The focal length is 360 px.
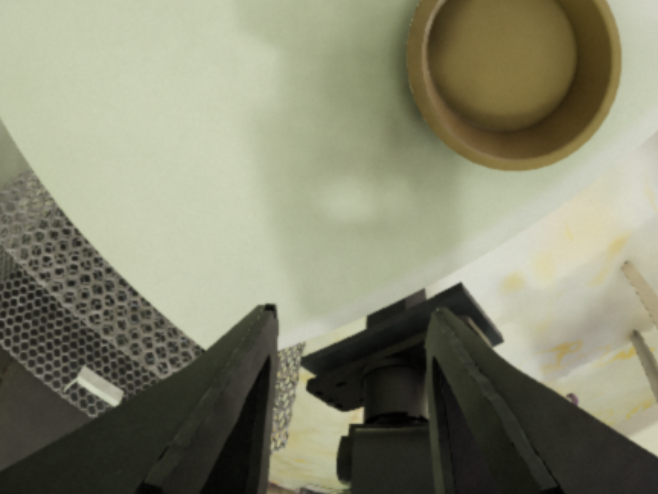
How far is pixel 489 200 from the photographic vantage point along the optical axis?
7.24 inches

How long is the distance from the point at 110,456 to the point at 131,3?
202 mm

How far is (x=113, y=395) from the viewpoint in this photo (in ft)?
1.675

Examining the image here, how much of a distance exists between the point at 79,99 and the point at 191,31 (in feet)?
0.312

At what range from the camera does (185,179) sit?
20.0 centimetres

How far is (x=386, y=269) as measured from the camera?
22.1cm

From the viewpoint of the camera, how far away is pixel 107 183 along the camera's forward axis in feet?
0.691

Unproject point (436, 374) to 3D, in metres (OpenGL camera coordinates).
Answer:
(0.027, -0.034, -0.088)

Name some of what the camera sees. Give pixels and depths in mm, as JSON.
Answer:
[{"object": "mesh container", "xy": [90, 377], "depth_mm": 502}, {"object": "bowl", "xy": [552, 78], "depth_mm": 135}]

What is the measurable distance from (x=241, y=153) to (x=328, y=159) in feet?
0.158

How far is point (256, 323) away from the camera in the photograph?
0.086 metres

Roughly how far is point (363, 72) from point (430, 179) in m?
0.066

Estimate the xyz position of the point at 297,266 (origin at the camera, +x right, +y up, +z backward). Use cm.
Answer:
(-2.0, -1.2, -22.8)

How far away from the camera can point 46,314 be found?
0.590m

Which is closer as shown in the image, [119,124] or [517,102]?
[517,102]

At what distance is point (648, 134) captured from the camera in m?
0.144

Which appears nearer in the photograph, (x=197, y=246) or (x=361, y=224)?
(x=361, y=224)

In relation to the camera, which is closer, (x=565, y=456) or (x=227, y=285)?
(x=565, y=456)
